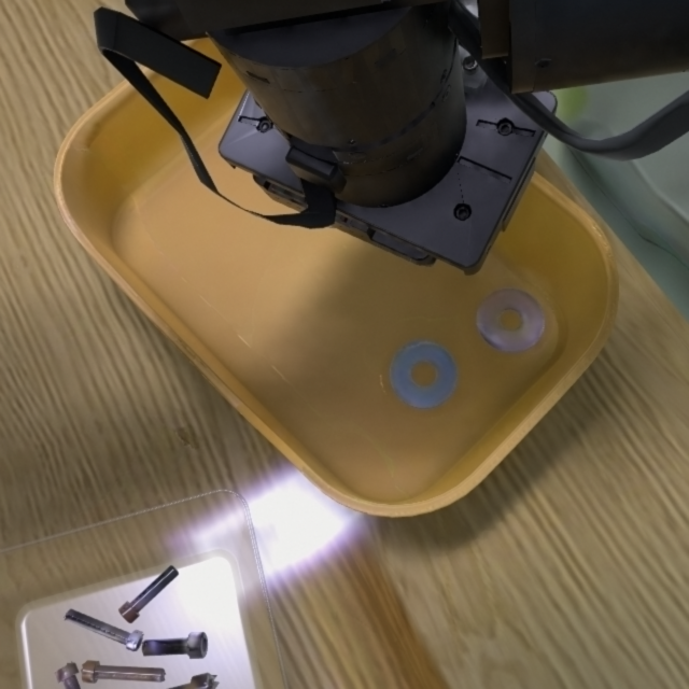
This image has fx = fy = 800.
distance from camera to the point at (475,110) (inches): 10
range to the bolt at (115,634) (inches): 13
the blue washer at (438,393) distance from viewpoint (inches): 15
